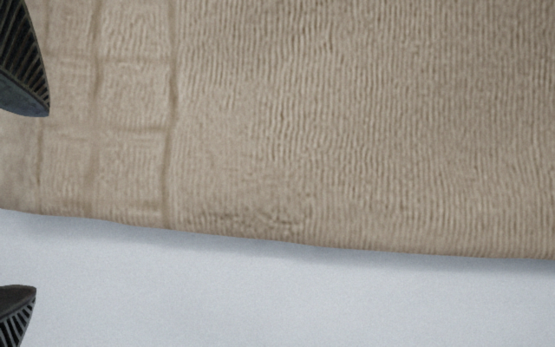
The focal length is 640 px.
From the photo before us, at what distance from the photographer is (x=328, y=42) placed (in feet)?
0.797

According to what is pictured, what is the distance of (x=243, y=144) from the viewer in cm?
24.6

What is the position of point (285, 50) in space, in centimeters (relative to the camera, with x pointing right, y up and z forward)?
(0.3, 4.7, 24.4)

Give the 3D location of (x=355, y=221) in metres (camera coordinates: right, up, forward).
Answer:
(0.029, -0.018, 0.237)

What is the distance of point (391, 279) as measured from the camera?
248mm

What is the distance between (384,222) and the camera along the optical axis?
0.776 feet

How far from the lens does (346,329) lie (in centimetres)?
24.8

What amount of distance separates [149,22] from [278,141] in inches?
2.84

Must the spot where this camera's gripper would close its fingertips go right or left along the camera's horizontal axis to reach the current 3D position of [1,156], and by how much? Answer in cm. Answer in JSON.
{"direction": "left", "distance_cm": 3.0}

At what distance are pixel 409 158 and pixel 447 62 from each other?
0.039 m

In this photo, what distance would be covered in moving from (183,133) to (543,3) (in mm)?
145

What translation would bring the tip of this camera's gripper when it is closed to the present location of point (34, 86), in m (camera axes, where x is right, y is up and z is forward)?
(0.010, 0.032, -0.024)

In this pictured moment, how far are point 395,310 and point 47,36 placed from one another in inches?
6.84

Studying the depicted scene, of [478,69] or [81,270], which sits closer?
[478,69]

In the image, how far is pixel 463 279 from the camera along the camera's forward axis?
24.5 centimetres

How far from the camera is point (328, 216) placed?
23.8 centimetres

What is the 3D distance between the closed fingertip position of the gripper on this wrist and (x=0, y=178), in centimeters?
5.6

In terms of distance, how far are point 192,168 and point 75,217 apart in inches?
2.27

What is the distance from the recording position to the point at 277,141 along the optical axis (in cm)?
24.5

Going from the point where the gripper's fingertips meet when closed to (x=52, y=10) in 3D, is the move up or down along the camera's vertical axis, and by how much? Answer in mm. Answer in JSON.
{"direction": "up", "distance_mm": 73}

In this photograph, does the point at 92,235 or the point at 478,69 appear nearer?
the point at 478,69

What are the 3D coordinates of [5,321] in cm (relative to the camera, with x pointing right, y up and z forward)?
(-6.8, -3.7, 16.0)

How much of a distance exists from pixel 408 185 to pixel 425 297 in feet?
0.147

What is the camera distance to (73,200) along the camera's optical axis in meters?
0.245
